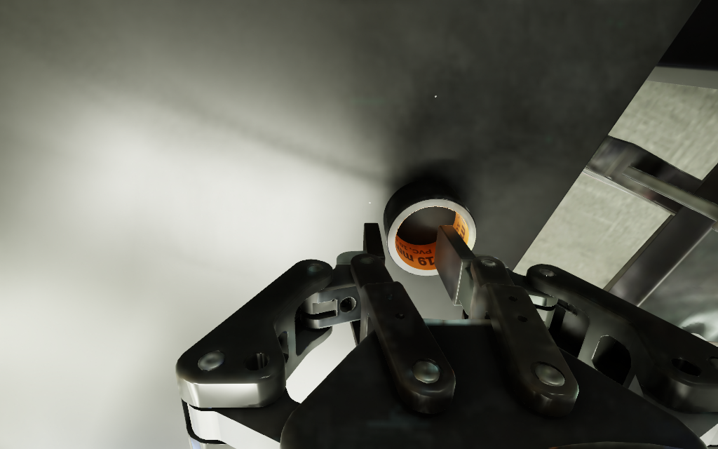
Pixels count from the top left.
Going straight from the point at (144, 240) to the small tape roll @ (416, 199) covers 161 mm.
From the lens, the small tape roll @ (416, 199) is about 172 mm away.
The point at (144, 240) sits 206 mm from the camera.
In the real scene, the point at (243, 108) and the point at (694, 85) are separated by 374 mm, point to point.
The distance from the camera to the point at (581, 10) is 156 mm.
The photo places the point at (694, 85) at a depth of 299 mm.
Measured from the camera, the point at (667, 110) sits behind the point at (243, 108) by 712 mm.
